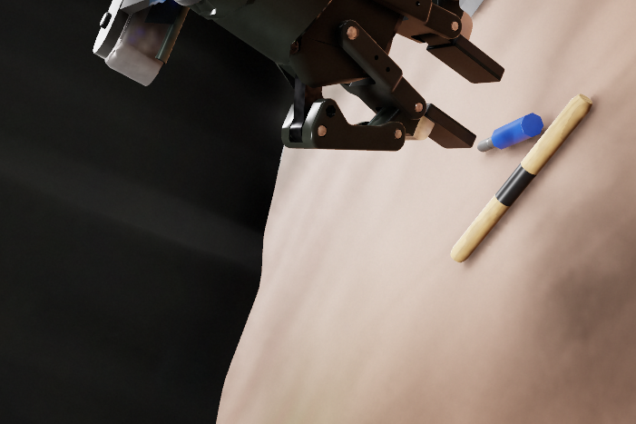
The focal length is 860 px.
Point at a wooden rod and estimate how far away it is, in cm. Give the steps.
Position in the image: (506, 195)
Endpoints: (453, 260), (587, 97)
Size in the image = sqrt((587 - 453)^2 + (260 - 97)^2) = 211 px
Physical size ≈ 11.0 cm
Distance from the camera = focal length * physical size / size in the image = 860 * 11.0 / 211 = 44.8 cm
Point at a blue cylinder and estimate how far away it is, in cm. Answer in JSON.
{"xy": [508, 132], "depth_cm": 47.0}
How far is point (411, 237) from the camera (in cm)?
58.7
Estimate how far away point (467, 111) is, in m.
0.582
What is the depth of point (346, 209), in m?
0.770
